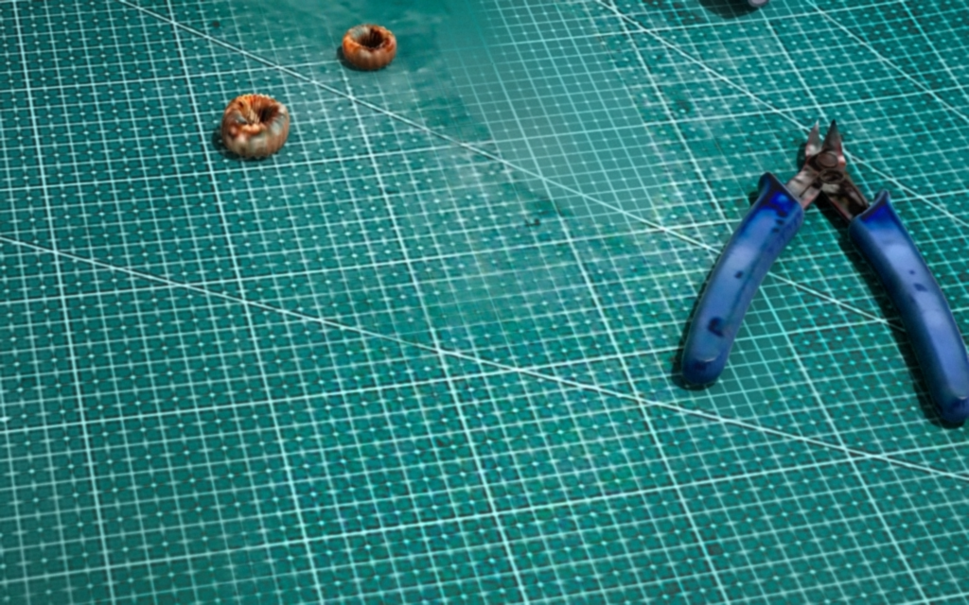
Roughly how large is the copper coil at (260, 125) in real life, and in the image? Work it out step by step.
Physical span ≈ 2.1 cm
Endpoints: (220, 125), (289, 125)
Span in the image = 289 − 220 = 69 px
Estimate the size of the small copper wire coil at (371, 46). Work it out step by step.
Physical span ≈ 1.8 cm
Endpoints: (342, 46), (396, 46)
Span in the image = 396 − 342 = 54 px
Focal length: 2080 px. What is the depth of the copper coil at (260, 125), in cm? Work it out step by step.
Distance from the camera = focal length × physical span ÷ span in the image = 2080 × 2.1 ÷ 69 = 63.3 cm
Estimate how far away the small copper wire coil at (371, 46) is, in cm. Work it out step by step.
Distance from the camera = focal length × physical span ÷ span in the image = 2080 × 1.8 ÷ 54 = 69.3 cm
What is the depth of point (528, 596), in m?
0.522
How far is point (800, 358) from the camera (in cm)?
59.2
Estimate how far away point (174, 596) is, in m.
0.512
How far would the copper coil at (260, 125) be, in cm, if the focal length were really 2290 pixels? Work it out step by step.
Distance from the camera = focal length × physical span ÷ span in the image = 2290 × 2.1 ÷ 69 = 69.7 cm
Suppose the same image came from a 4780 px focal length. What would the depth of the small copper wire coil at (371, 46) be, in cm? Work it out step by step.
Distance from the camera = focal length × physical span ÷ span in the image = 4780 × 1.8 ÷ 54 = 159.3 cm
